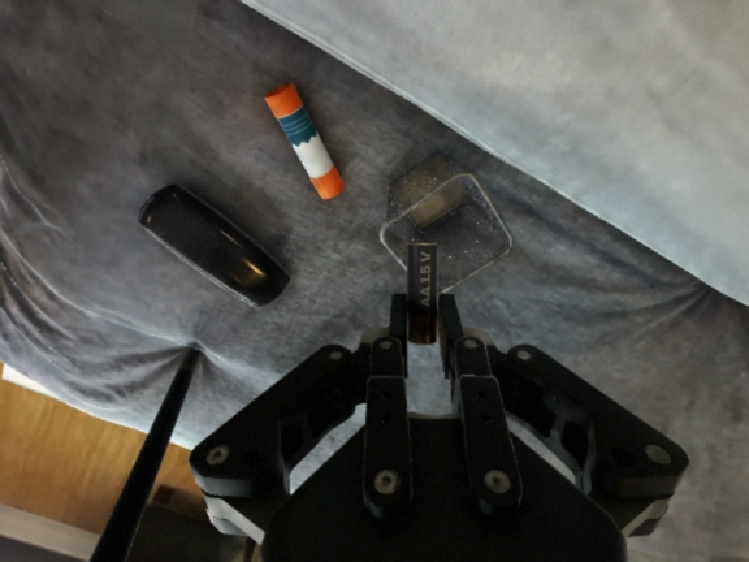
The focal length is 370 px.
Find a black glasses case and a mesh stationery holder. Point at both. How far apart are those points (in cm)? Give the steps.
Black glasses case: at (265, 281), depth ≈ 41.9 cm
Mesh stationery holder: at (431, 204), depth ≈ 42.2 cm
Offset in the image plane ≈ 20.5 cm
Depth offset = 42.2 - 41.9 = 0.3 cm
Distance = √(offset in the image plane² + depth offset²) = √(20.5² + 0.3²) = 20.5 cm
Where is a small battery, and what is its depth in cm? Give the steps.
Location: (416, 262)
Edge pixels: (422, 243), (422, 345)
Size in the image = 345 - 243 = 102 px
Actual size ≈ 4.8 cm
Distance from the camera = focal length · actual size / size in the image = 370 · 4.8 / 102 = 17.4 cm
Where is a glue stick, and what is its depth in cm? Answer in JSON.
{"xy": [319, 161], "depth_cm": 35.4}
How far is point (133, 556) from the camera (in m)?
1.202
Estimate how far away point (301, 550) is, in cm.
8.0
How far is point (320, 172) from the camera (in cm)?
36.0
